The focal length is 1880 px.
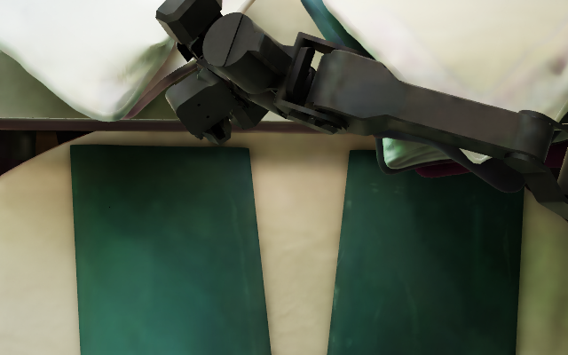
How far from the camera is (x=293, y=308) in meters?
2.07

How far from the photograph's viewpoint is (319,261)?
2.08 metres

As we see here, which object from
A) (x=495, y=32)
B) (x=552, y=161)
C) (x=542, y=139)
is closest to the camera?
(x=542, y=139)

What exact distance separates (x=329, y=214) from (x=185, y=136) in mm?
185

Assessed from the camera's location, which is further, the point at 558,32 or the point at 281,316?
the point at 281,316

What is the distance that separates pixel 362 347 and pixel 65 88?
0.43 metres

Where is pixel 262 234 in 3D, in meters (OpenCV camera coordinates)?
(-0.024, 0.064, 2.089)

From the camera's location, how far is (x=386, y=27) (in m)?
1.85

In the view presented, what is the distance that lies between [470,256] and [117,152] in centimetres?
41.0

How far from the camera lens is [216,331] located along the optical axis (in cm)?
205.1

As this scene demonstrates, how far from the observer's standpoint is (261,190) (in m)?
2.10

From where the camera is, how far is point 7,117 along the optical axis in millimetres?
2059

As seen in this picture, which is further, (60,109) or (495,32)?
(60,109)

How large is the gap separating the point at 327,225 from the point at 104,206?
0.25 metres

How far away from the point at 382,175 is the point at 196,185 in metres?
0.21

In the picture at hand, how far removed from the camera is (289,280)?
6.816 ft

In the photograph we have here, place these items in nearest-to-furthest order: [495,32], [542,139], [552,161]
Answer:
[542,139], [495,32], [552,161]

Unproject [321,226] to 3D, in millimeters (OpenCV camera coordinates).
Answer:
(42, 55, 2096)

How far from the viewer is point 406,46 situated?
6.065 ft

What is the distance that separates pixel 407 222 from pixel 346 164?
9.6 cm

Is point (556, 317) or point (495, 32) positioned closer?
point (495, 32)

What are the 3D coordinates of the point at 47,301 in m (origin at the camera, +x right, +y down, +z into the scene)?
(-0.259, 0.136, 2.056)

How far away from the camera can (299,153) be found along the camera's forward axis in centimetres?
211.6
